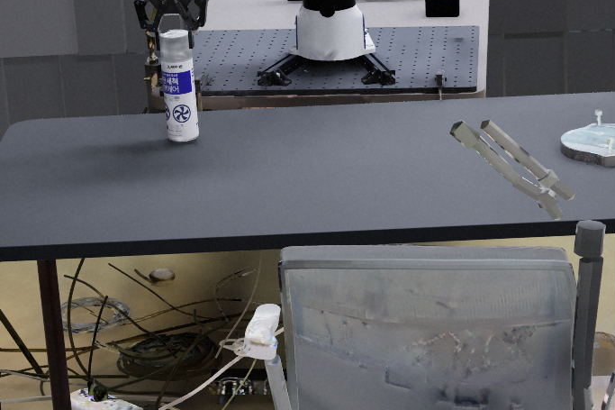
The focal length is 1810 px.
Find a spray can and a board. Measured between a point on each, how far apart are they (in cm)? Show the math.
Spray can: pixel (181, 123), depth ≈ 347.4 cm
Board: pixel (610, 150), depth ≈ 325.5 cm
Difference in the image plane ≈ 79.1 cm
Depth difference = 347.4 - 325.5 = 21.9 cm
Distance = √(difference in the image plane² + depth difference²) = √(79.1² + 21.9²) = 82.1 cm
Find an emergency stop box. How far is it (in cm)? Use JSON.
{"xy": [450, 7], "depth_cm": 425.1}
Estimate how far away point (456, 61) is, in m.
3.87
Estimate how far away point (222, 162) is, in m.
3.38
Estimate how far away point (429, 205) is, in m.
3.12
